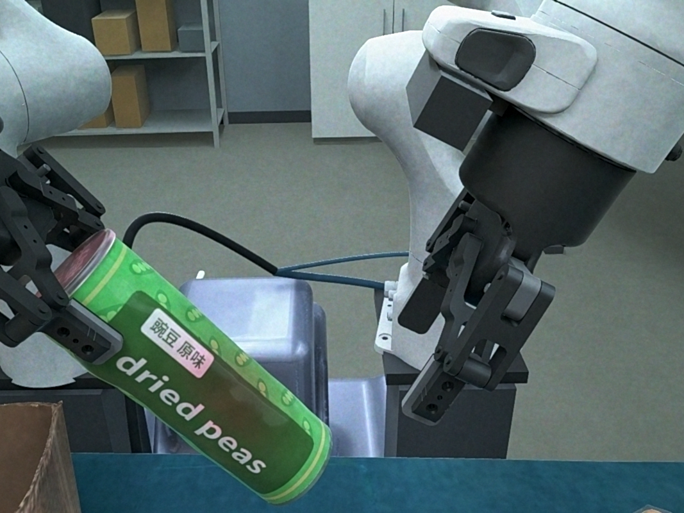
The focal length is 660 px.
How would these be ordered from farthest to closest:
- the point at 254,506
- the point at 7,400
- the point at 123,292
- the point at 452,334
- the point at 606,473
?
the point at 7,400 > the point at 606,473 > the point at 254,506 > the point at 123,292 > the point at 452,334

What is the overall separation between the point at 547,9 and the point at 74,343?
0.282 metres

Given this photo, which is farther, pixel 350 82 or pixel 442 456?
pixel 442 456

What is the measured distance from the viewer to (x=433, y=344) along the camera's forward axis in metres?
0.789

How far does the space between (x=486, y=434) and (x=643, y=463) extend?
192 millimetres

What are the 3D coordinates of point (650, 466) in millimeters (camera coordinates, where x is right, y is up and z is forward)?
(314, -214, 690)

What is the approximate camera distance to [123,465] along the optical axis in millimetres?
685

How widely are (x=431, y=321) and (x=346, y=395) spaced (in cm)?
91.2

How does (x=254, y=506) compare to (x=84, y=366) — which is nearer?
(x=84, y=366)

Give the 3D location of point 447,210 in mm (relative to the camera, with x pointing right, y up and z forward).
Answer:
(112, 50, 714)

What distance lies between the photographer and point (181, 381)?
377 millimetres

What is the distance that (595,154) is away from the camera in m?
0.308

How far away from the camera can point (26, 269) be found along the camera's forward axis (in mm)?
325

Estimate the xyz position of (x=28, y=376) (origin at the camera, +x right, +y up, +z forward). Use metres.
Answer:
(-0.374, -0.143, 0.778)

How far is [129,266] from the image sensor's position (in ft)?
1.195

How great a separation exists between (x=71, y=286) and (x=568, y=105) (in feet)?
0.843

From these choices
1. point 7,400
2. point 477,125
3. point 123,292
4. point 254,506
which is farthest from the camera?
point 7,400

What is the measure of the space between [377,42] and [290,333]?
37.4cm

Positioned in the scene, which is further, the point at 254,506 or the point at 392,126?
the point at 392,126

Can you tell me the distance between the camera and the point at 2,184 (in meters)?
0.347

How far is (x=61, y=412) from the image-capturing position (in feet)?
1.792

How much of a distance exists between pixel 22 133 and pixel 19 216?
39.8cm

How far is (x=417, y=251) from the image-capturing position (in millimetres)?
765
